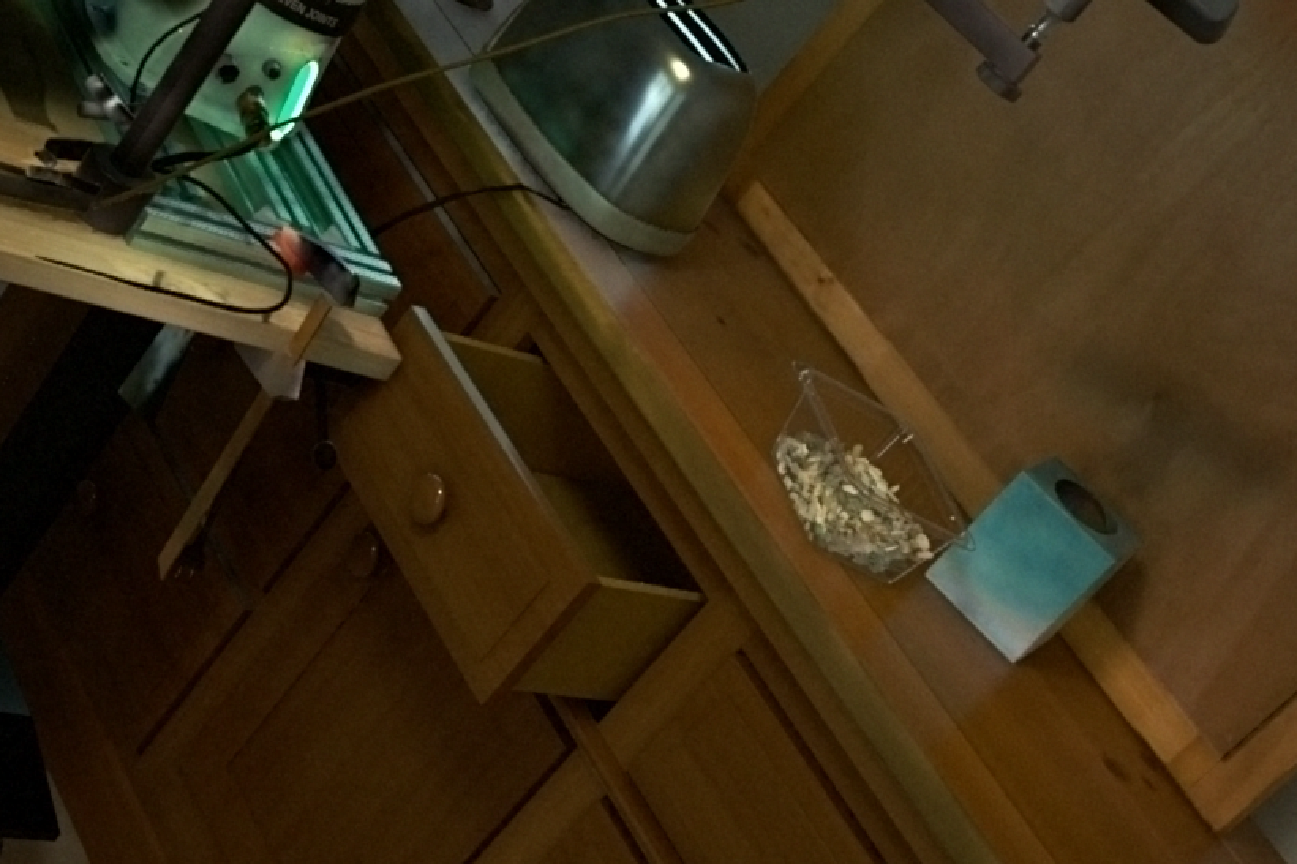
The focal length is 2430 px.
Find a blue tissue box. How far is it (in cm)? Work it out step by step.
Location: (1051, 555)
Opposite edges: (985, 509), (1082, 605)
Apparent span = √((1082 - 985)² + (605 - 509)²) = 136 px
Physical span ≈ 12.6 cm
Depth = focal length · physical span / apparent span = 2430 · 12.6 / 136 = 225.1 cm
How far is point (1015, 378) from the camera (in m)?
2.304
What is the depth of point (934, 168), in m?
2.401
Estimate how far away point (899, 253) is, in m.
2.412
